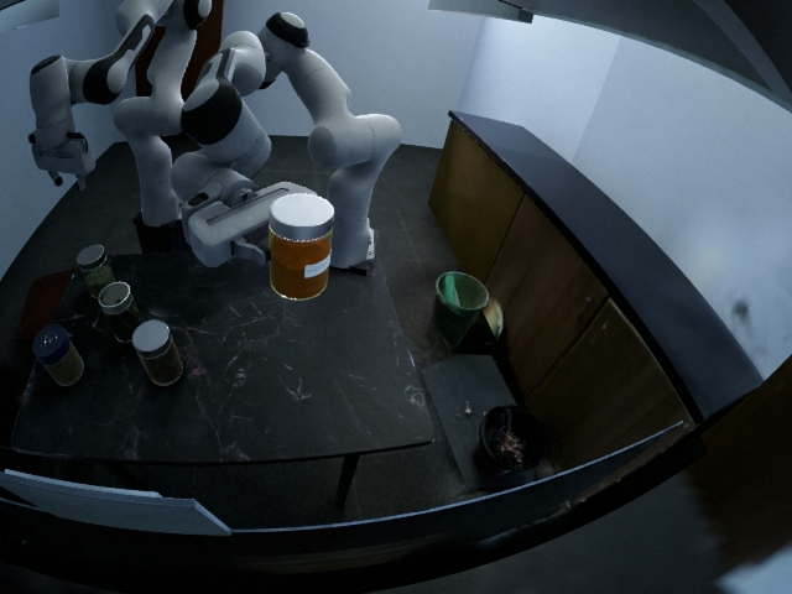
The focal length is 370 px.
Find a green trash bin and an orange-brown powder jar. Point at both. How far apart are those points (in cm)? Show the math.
Green trash bin: at (449, 305), depth: about 158.6 cm
Orange-brown powder jar: at (297, 258), depth: about 41.8 cm
Difference across the image: about 35.7 cm
Depth difference = 158.6 - 41.8 = 116.8 cm
Distance = sqrt(difference across the image^2 + depth difference^2) = sqrt(35.7^2 + 116.8^2) = 122.1 cm
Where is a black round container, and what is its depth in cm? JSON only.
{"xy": [507, 434], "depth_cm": 134.1}
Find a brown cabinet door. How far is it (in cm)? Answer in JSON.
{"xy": [540, 266], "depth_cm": 155.8}
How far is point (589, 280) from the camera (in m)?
1.261
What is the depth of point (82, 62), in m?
0.444
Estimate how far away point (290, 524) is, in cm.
107.8
